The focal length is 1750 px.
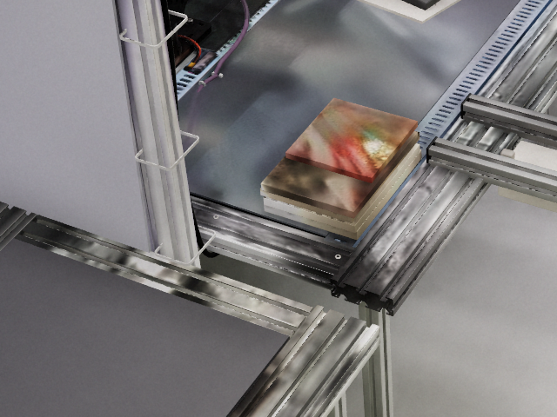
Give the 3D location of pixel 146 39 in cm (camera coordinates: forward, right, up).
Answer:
(204.4, -15.4, 19.8)

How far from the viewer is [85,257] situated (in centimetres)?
229.6

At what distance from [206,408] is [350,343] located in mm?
200

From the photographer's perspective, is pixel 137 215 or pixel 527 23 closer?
pixel 137 215

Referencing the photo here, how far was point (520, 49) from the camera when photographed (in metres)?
2.571

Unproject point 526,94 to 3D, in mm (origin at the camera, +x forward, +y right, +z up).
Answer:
(2485, 353, 163)

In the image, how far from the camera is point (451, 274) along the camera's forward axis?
334.4cm

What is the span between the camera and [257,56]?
2.599 m

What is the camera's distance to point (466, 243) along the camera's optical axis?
3410 millimetres

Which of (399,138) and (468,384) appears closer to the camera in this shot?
(399,138)

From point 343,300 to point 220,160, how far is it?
950 mm

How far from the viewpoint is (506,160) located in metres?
2.334

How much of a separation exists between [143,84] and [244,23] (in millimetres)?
550

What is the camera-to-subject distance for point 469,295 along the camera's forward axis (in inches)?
129.77

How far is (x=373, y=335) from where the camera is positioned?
2.139m

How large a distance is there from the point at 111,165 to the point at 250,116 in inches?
13.02

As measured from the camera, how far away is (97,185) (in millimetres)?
2252

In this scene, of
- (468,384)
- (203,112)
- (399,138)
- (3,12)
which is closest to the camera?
(3,12)

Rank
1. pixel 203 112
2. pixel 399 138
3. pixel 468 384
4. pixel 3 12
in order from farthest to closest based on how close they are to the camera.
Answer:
1. pixel 468 384
2. pixel 203 112
3. pixel 399 138
4. pixel 3 12

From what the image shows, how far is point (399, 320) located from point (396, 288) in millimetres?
1076

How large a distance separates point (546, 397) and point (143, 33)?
133.2 cm

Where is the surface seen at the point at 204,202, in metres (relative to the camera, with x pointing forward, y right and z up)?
(2.348, -0.100, 0.008)

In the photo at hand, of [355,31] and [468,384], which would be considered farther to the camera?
[468,384]
